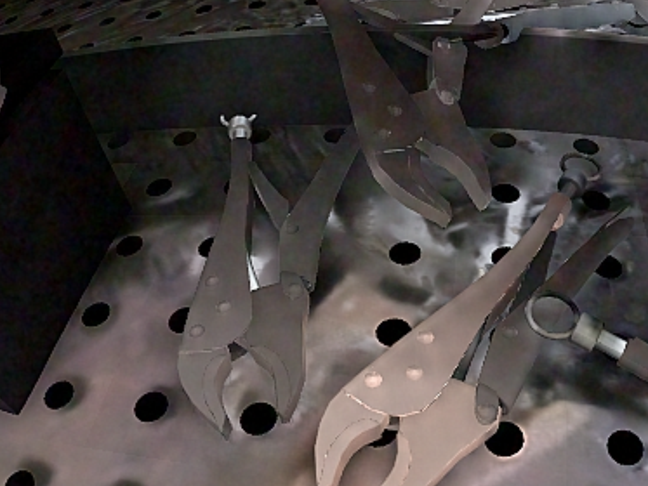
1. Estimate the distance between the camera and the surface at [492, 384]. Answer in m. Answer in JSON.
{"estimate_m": 0.250}
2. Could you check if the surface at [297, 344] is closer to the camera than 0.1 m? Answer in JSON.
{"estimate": false}
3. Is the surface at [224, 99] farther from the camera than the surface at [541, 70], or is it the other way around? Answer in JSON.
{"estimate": "surface at [224, 99]"}
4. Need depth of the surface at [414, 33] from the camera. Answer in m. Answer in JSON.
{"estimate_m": 0.355}
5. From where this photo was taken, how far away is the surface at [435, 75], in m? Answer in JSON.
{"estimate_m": 0.335}
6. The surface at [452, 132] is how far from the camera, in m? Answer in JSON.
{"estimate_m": 0.318}
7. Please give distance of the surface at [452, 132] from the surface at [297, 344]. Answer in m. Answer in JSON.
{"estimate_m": 0.130}
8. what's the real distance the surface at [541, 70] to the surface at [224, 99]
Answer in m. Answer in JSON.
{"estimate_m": 0.197}
